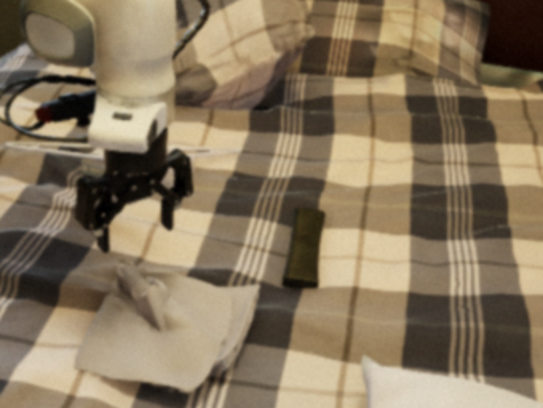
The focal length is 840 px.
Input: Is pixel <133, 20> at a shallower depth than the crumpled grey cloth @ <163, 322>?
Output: yes
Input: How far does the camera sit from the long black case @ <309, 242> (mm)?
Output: 1284 millimeters
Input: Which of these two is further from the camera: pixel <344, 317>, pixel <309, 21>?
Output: pixel <309, 21>
